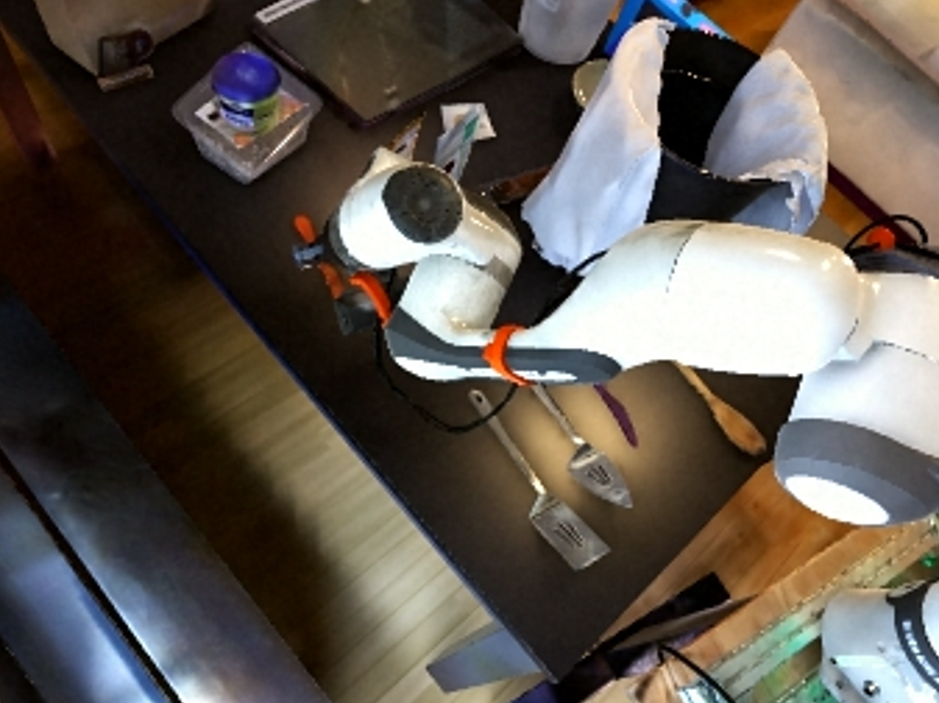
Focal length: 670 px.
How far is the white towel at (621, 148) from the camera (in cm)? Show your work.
Actual span ≈ 11.8 cm
Endpoints: (578, 122), (657, 170)
Apparent span = √((657 − 578)² + (170 − 122)²) = 92 px
Depth = focal length × actual span / apparent span = 670 × 11.8 / 92 = 85.9 cm
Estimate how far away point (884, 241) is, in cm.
47.7
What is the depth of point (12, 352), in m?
1.11
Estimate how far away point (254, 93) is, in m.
0.89
